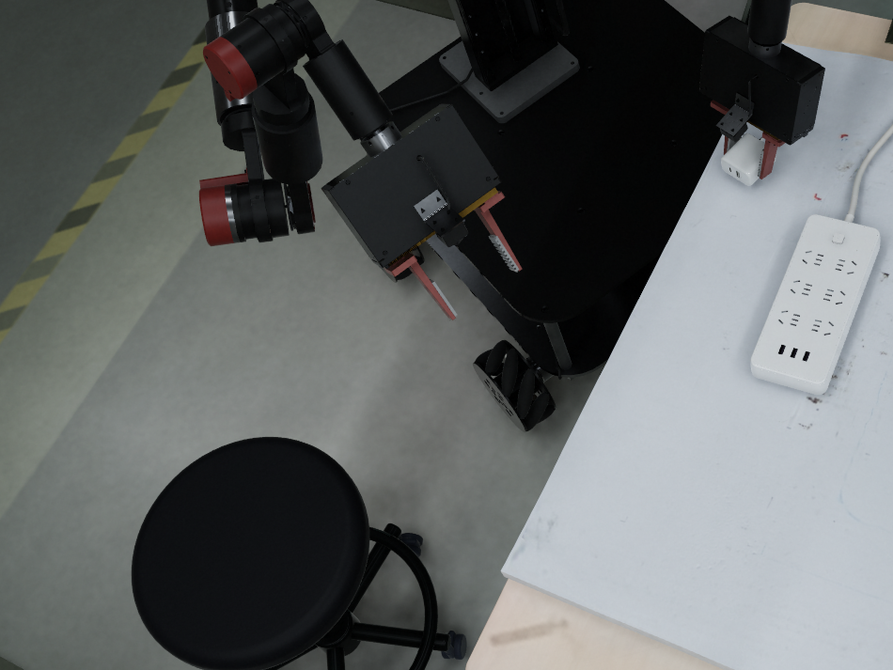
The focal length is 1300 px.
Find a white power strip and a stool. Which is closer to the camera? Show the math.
White power strip: pixel (837, 287), depth ≈ 147.4 cm
Stool: pixel (218, 557), depth ≈ 169.8 cm
Compare the depths: 147.4 < 169.8
Closer: white power strip
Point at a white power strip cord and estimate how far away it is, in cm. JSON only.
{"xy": [853, 209], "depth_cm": 153.5}
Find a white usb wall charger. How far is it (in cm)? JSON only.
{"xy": [733, 162], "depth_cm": 157.9}
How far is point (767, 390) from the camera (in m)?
1.458
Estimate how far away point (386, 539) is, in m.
2.049
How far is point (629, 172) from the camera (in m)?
2.049
